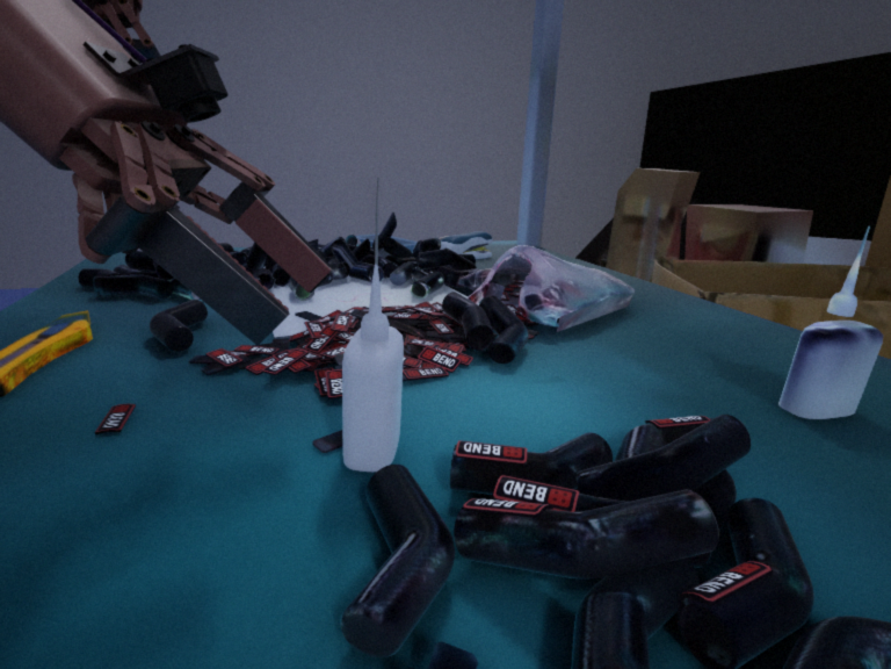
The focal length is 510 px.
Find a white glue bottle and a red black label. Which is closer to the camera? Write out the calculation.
White glue bottle: pixel (378, 362), depth ≈ 24.8 cm
Red black label: pixel (455, 355), depth ≈ 41.8 cm
Depths: 24.8 < 41.8
Closer to the camera: white glue bottle
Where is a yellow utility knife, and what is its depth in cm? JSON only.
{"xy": [59, 332], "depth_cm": 42.4}
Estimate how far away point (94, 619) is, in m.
0.183
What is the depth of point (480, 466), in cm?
24.7
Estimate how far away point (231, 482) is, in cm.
26.1
